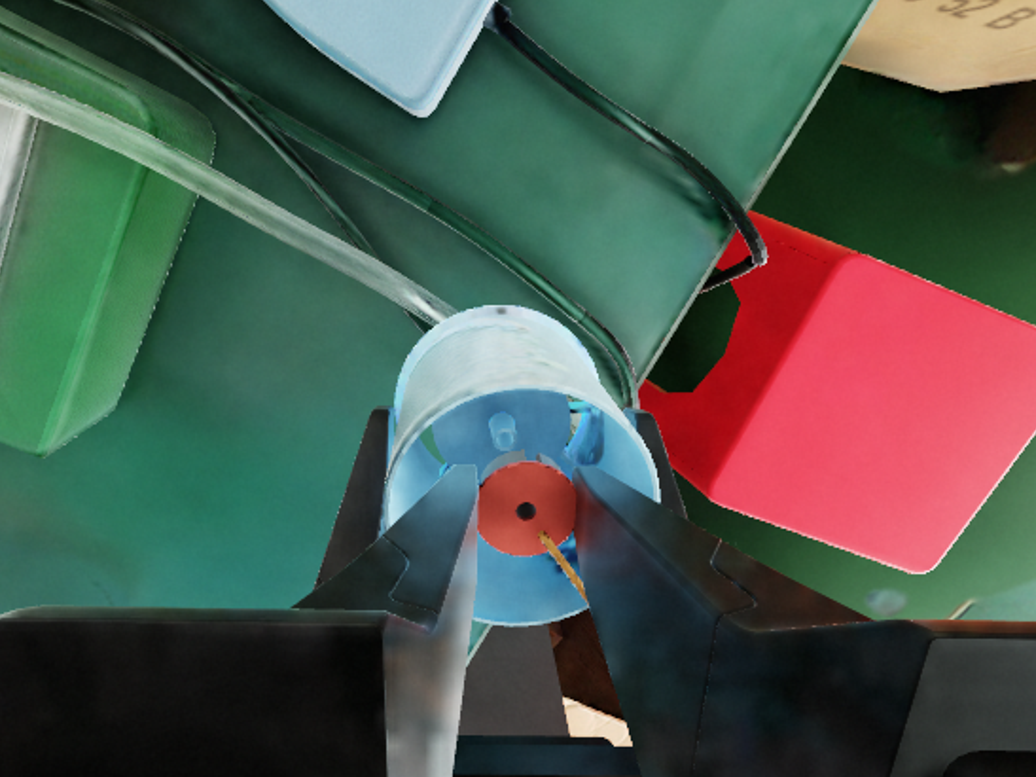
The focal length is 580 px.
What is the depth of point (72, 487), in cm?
25.6
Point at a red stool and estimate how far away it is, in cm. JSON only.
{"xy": [830, 431], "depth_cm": 52.9}
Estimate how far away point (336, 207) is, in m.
0.205
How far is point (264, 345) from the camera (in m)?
0.236
